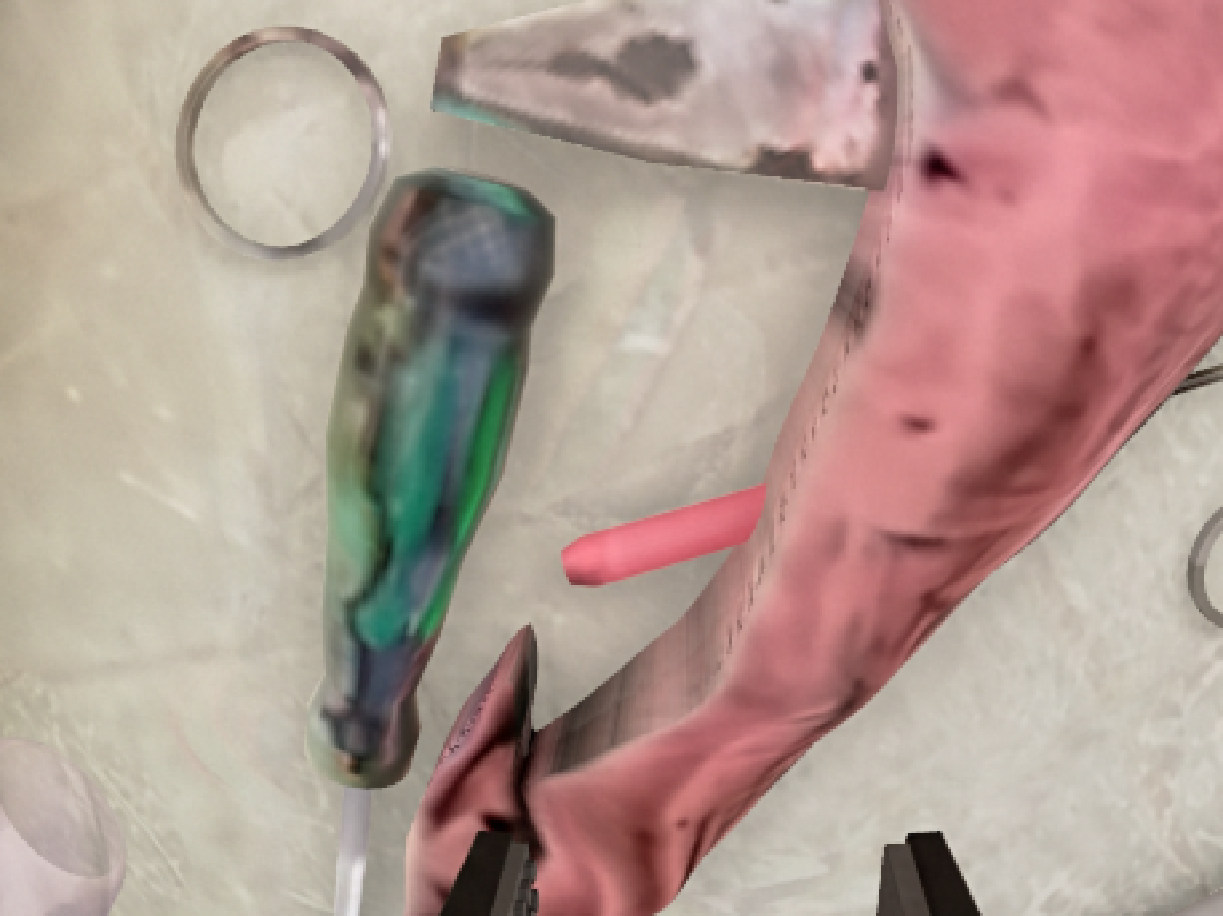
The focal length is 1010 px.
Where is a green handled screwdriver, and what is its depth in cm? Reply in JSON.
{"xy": [425, 468], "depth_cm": 15.7}
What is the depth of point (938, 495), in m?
0.155
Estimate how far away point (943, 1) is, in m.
0.146
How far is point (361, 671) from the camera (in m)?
0.170
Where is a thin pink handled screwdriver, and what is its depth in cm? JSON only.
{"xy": [727, 514], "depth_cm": 17.9}
